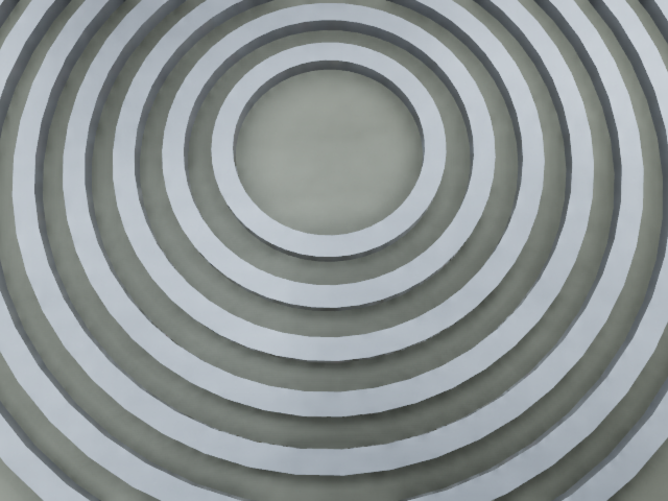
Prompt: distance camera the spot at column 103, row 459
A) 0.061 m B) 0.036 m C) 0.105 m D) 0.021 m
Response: A

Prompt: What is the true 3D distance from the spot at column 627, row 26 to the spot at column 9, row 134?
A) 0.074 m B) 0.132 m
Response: A

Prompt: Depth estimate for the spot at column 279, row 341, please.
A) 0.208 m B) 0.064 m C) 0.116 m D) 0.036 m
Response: B

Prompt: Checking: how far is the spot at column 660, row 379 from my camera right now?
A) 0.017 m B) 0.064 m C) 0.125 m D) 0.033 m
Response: B

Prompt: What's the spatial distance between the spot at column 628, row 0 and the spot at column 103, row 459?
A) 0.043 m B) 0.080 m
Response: B

